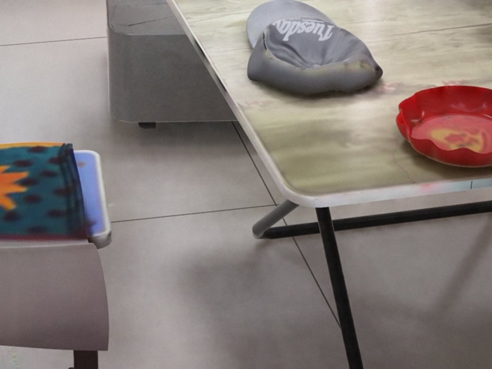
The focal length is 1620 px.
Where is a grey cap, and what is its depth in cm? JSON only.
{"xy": [319, 50], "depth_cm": 241.1}
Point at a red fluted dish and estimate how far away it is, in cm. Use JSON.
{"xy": [438, 124], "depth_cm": 225.4}
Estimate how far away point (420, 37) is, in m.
2.51
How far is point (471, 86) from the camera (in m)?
2.28
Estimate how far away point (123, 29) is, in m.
3.08
